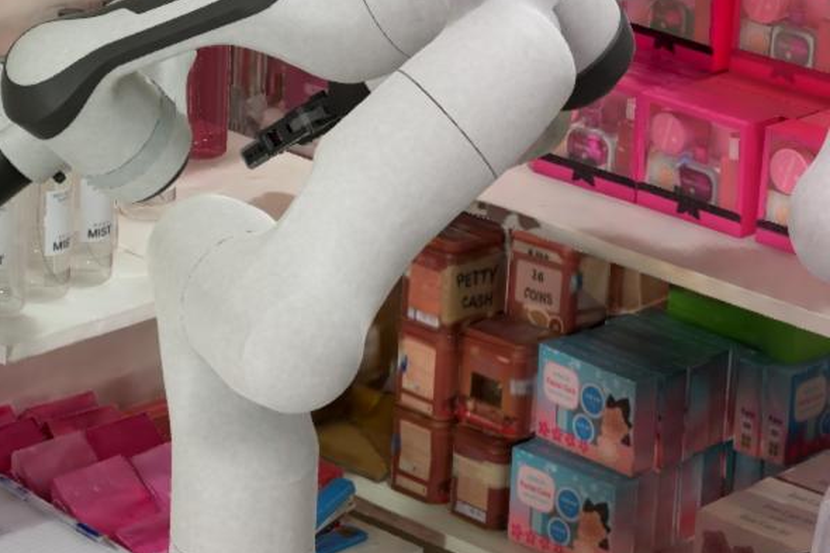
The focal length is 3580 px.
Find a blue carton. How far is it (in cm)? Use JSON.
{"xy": [580, 412], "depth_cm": 363.0}
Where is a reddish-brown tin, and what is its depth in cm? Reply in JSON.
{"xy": [514, 366], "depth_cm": 365.6}
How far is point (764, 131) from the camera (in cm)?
345.1
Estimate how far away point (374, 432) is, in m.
3.884
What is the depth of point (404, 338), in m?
3.740
